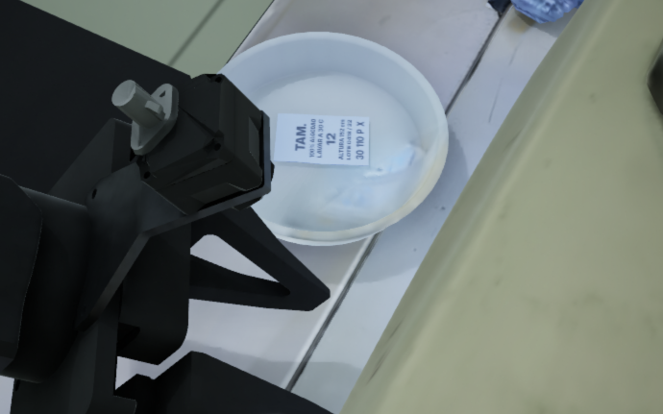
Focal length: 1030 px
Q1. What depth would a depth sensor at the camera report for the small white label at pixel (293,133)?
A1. 18.2 inches

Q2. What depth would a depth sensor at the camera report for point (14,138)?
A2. 42.0 inches

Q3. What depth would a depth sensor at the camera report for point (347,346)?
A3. 16.3 inches

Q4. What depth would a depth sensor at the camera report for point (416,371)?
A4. 7.3 inches

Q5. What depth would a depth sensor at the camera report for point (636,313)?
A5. 7.3 inches

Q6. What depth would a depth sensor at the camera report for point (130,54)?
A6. 44.5 inches

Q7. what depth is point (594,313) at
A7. 7.3 inches

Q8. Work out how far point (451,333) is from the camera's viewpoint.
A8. 7.4 inches

